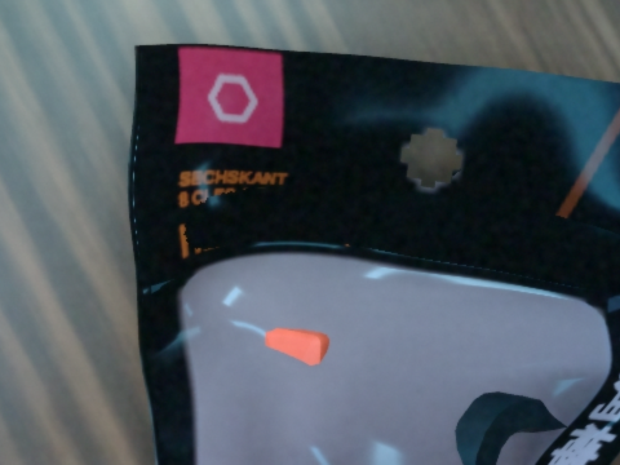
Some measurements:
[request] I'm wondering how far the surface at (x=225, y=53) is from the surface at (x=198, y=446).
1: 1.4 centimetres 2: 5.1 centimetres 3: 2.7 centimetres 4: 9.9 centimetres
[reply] 2
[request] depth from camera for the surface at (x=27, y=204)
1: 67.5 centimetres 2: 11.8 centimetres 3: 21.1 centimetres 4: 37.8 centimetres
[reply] 2
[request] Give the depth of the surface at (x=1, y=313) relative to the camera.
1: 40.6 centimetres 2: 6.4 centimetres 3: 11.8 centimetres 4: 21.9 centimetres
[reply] 3
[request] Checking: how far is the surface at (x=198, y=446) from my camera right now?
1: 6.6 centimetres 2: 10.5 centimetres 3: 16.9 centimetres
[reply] 2
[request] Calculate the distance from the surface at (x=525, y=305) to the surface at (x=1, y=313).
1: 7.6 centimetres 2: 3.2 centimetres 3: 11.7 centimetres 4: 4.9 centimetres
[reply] 1
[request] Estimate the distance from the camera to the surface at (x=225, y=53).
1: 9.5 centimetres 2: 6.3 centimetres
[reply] 1
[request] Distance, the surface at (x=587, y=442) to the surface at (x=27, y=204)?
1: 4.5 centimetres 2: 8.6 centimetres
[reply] 2
